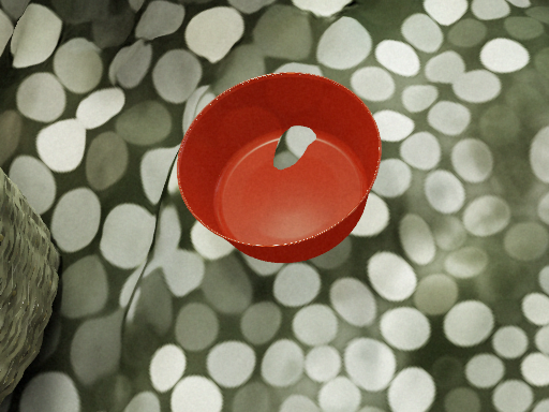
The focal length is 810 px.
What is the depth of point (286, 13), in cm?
56.0
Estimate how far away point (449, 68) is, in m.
0.533
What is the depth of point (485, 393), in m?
0.443
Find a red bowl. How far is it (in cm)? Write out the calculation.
Pixel: (236, 167)
Edge pixels: (228, 242), (335, 81)
Size in pixels = sqrt((335 - 228)**2 + (242 - 81)**2) = 193 px
Physical size ~ 11.6 cm
Depth = focal length * physical size / size in pixels = 810 * 11.6 / 193 = 48.7 cm
